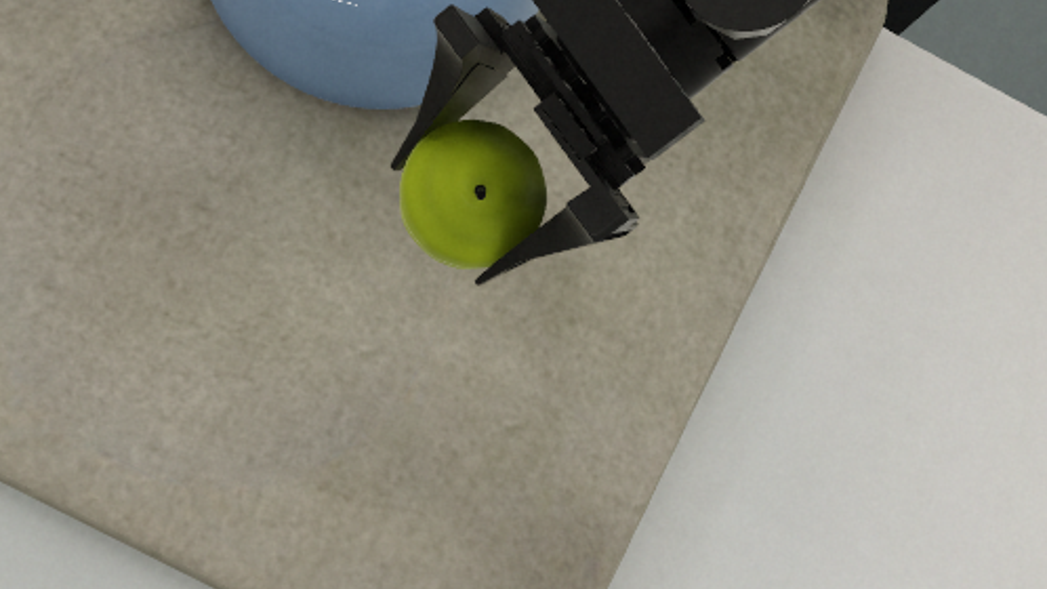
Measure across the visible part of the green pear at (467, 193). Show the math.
True span: about 6.9 cm
Edges: (412, 237), (529, 145)
Apparent span = sqrt((529 - 412)^2 + (237 - 145)^2) = 149 px
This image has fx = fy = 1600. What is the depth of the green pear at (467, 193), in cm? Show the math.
Depth = focal length * true span / apparent span = 1600 * 6.9 / 149 = 74.1 cm
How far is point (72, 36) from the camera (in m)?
0.874
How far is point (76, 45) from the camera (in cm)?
87.3
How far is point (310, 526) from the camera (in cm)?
86.2
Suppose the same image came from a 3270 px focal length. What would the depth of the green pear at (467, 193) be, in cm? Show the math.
Depth = focal length * true span / apparent span = 3270 * 6.9 / 149 = 151.4 cm
